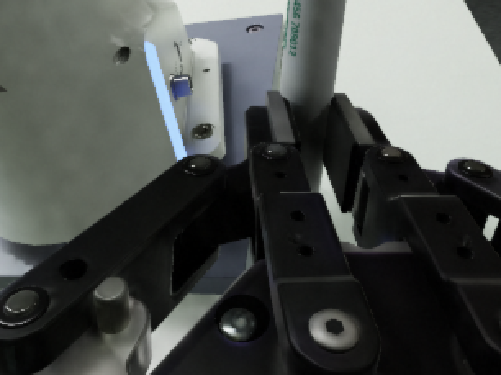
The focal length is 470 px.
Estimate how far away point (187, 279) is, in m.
0.11
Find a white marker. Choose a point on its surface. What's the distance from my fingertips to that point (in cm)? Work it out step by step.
Where the fingertips would meet: at (301, 119), depth ≈ 16.0 cm
White marker: at (321, 25), depth ≈ 13.2 cm
Forward = object depth - fingertip depth = 13.2 - 16.0 = -2.8 cm
Right of the fingertips ≈ 0.2 cm
Down from the fingertips ≈ -2.5 cm
Total distance = √(forward² + right² + down²) = √((-2.8)² + 0.2² + (-2.5)²) = 3.8 cm
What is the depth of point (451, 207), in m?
0.09
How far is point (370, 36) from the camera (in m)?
0.44
